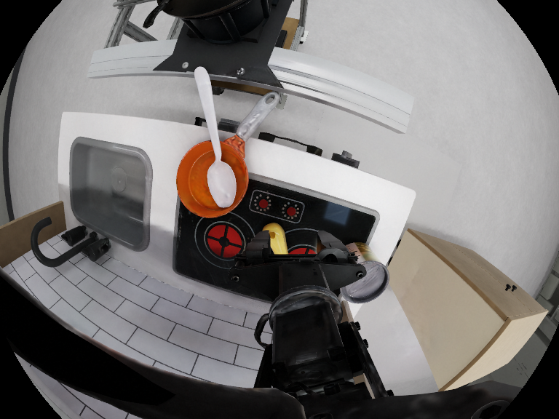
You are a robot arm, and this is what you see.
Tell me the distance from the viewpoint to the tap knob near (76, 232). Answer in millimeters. around 270 mm
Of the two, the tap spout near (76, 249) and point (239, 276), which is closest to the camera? point (239, 276)
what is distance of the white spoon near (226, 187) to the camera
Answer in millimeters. around 246 mm
